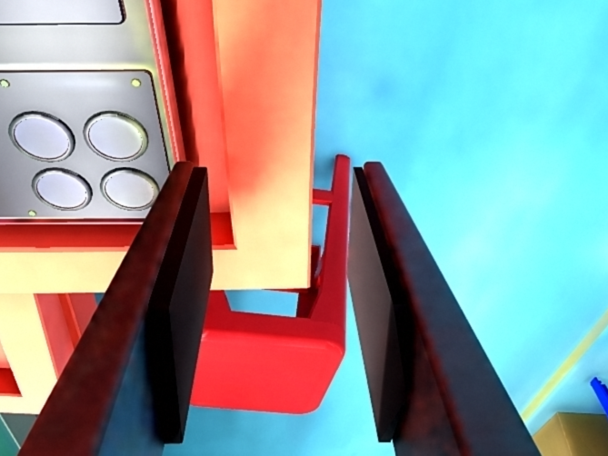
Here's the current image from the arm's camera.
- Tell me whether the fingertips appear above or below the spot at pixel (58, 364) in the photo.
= above
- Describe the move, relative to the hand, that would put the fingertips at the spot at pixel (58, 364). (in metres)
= left: 0.103, down: 0.127 and forward: 0.093
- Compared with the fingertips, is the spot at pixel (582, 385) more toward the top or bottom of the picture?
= bottom
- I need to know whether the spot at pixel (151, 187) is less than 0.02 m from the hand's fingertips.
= nope
